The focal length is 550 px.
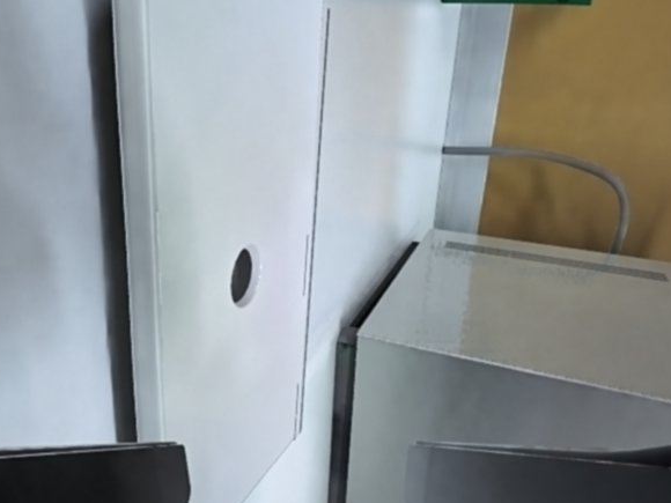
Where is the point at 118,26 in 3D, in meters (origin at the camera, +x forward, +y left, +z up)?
(0.117, 0.045, 0.046)

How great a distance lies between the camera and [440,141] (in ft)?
2.02

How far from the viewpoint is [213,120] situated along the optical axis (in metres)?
0.14

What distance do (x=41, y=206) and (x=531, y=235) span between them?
0.62 metres

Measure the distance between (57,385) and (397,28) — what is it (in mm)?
321

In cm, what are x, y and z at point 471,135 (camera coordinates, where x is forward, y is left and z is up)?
(63.3, -14.8, 12.4)

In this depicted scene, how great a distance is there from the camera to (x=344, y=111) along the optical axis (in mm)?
306

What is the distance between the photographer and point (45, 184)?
0.12 m

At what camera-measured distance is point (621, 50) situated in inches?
23.04

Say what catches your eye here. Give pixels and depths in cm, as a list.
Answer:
- drip tray (140,219): 12.6 cm

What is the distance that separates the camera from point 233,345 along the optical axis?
0.17 meters

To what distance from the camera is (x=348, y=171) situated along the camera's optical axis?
33.1 centimetres

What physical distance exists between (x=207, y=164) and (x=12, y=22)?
0.165 ft

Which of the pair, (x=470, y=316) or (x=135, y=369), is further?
(x=470, y=316)

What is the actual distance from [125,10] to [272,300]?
0.344 feet

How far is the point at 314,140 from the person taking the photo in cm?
20.8
